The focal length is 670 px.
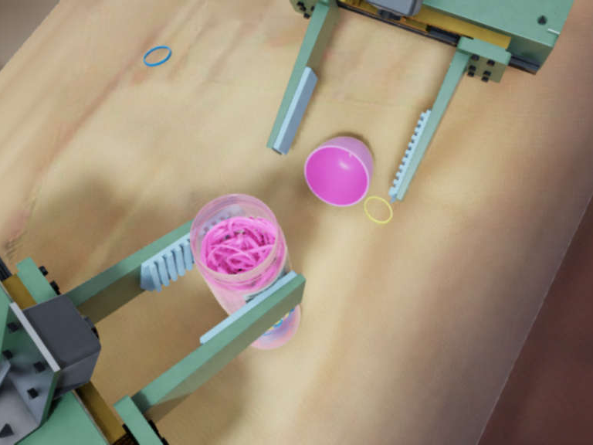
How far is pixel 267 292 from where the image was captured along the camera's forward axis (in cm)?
26.1

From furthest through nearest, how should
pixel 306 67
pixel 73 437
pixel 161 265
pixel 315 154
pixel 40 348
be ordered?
pixel 315 154, pixel 306 67, pixel 161 265, pixel 73 437, pixel 40 348

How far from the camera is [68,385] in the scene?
220 millimetres

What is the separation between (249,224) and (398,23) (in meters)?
0.156

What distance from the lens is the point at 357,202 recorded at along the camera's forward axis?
36.9 cm

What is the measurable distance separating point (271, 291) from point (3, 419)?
10.3 cm

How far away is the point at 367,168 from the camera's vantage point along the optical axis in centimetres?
35.6

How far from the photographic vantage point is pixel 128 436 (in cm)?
23.9

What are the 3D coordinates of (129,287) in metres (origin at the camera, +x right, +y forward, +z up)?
(-0.067, 0.270, -0.026)

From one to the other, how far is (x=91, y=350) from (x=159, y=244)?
66mm

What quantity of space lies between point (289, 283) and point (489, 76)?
0.172 m

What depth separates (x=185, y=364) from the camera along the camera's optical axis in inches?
9.64

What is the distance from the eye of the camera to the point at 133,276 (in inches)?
10.48

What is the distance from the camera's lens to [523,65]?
0.348 metres

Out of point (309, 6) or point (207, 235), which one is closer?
point (207, 235)

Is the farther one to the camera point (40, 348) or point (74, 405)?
point (74, 405)

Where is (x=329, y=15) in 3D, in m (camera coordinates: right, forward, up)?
(0.017, 0.354, 0.109)

